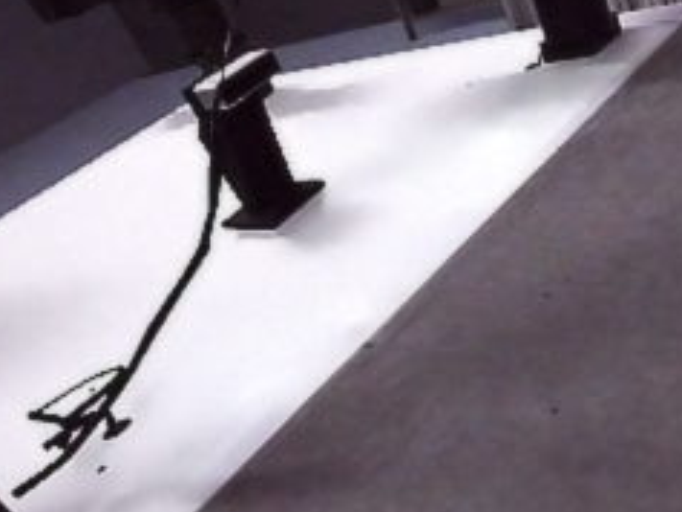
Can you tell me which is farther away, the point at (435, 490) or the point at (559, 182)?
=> The point at (559, 182) sits farther back.
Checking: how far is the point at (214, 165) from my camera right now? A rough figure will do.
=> That's 0.38 m.
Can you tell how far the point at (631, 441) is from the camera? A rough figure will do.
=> Roughly 0.31 m.
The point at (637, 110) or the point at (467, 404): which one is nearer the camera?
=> The point at (467, 404) is in front.
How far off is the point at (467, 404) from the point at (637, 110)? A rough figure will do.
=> Around 0.31 m.
